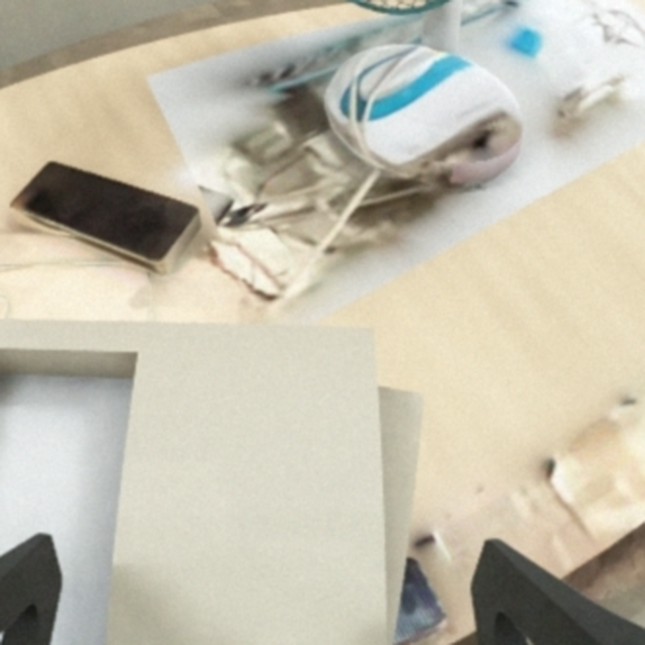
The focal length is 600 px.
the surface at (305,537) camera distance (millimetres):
125
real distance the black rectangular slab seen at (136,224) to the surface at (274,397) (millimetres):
351
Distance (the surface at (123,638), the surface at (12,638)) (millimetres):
26
